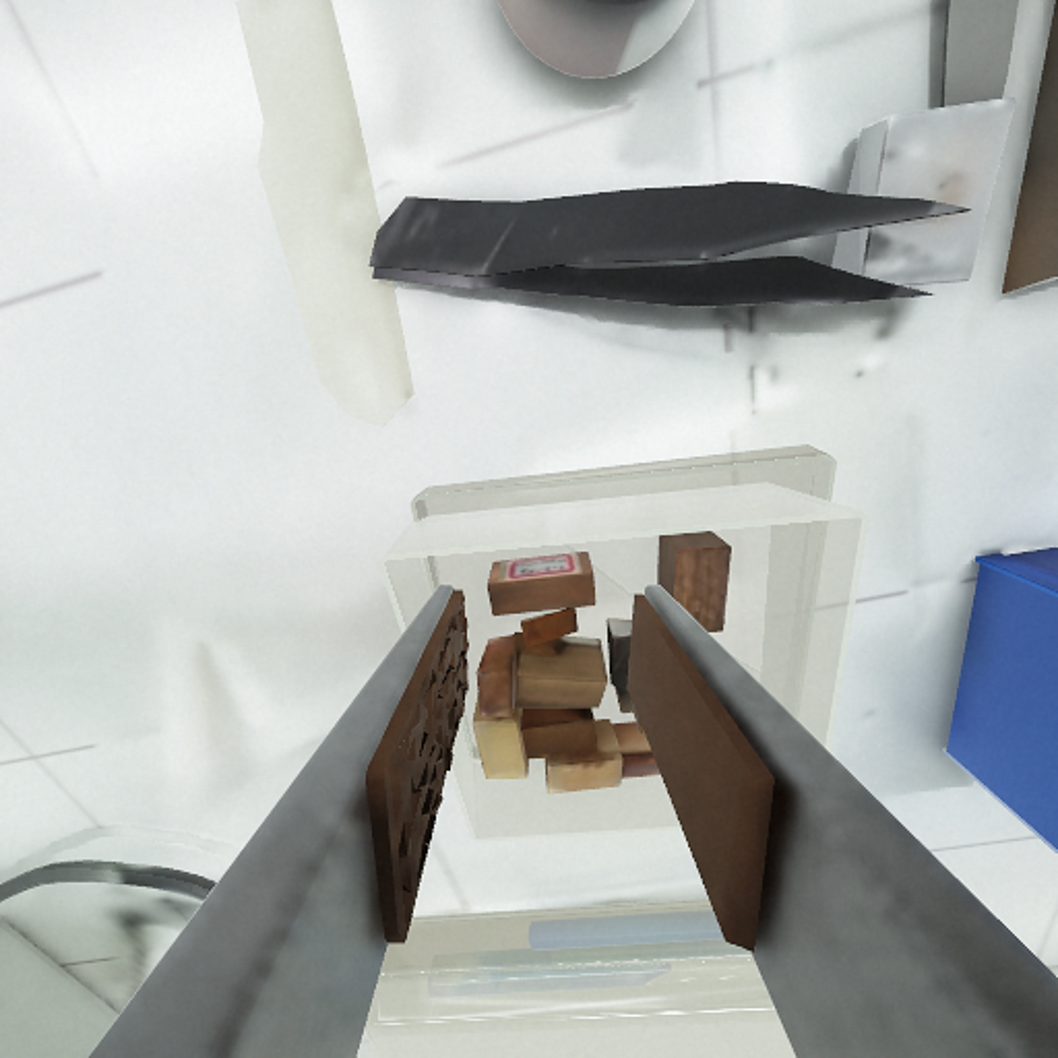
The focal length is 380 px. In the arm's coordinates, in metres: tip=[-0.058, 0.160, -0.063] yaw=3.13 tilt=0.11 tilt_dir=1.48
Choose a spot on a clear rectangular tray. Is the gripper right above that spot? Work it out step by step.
Clear rectangular tray: at (505, 492)
Where the gripper would land: (545, 581)
Error right in the picture ≈ -0.012 m
Error up in the picture ≈ 0.023 m
Picture right, in the arm's axes = (cos(yaw), sin(yaw)) = (cos(3.13), sin(3.13)) = (-1.000, 0.012)
Picture up, in the arm's axes = (-sin(yaw), cos(yaw)) = (-0.012, -1.000)
Move = error right * picture right + error up * picture up = -0.012 * (-1.000, 0.012) + 0.023 * (-0.012, -1.000) = (0.012, -0.023) m
New position = tip + move = (-0.058, 0.160) + (0.012, -0.023) = (-0.046, 0.137) m
Distance to move = sqrt(0.012^2 + (-0.023)^2) = 0.026 m
Lined up (within 0.02 m)? 0.026 >= 0.02, so no
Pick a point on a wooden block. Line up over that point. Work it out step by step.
Wooden block: at (598, 775)
Where the gripper would land: (545, 581)
Error right in the picture ≈ 0.021 m
Error up in the picture ≈ -0.081 m
Picture right, in the arm's axes = (cos(yaw), sin(yaw)) = (cos(3.13), sin(3.13)) = (-1.000, 0.012)
Picture up, in the arm's axes = (-sin(yaw), cos(yaw)) = (-0.012, -1.000)
Move = error right * picture right + error up * picture up = 0.021 * (-1.000, 0.012) + (-0.081) * (-0.012, -1.000) = (-0.020, 0.081) m
New position = tip + move = (-0.058, 0.160) + (-0.020, 0.081) = (-0.078, 0.241) m
Distance to move = sqrt((-0.020)^2 + 0.081^2) = 0.083 m
Lined up before moving (within 0.02 m)? 0.083 >= 0.02, so no
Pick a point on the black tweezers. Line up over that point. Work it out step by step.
Black tweezers: at (445, 255)
Where the gripper would land: (545, 581)
Error right in the picture ≈ -0.027 m
Error up in the picture ≈ 0.088 m
Picture right, in the arm's axes = (cos(yaw), sin(yaw)) = (cos(3.13), sin(3.13)) = (-1.000, 0.012)
Picture up, in the arm's axes = (-sin(yaw), cos(yaw)) = (-0.012, -1.000)
Move = error right * picture right + error up * picture up = -0.027 * (-1.000, 0.012) + 0.088 * (-0.012, -1.000) = (0.026, -0.088) m
New position = tip + move = (-0.058, 0.160) + (0.026, -0.088) = (-0.032, 0.072) m
Distance to move = sqrt(0.026^2 + (-0.088)^2) = 0.092 m
Lined up before moving (within 0.02 m)? 0.092 >= 0.02, so no
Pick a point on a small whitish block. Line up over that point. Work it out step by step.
Small whitish block: at (945, 170)
Where the gripper would land: (545, 581)
Error right in the picture ≈ 0.088 m
Error up in the picture ≈ 0.100 m
Picture right, in the arm's axes = (cos(yaw), sin(yaw)) = (cos(3.13), sin(3.13)) = (-1.000, 0.012)
Picture up, in the arm's axes = (-sin(yaw), cos(yaw)) = (-0.012, -1.000)
Move = error right * picture right + error up * picture up = 0.088 * (-1.000, 0.012) + 0.100 * (-0.012, -1.000) = (-0.089, -0.099) m
New position = tip + move = (-0.058, 0.160) + (-0.089, -0.099) = (-0.147, 0.061) m
Distance to move = sqrt((-0.089)^2 + (-0.099)^2) = 0.133 m
Lined up before moving (within 0.02 m)? 0.133 >= 0.02, so no
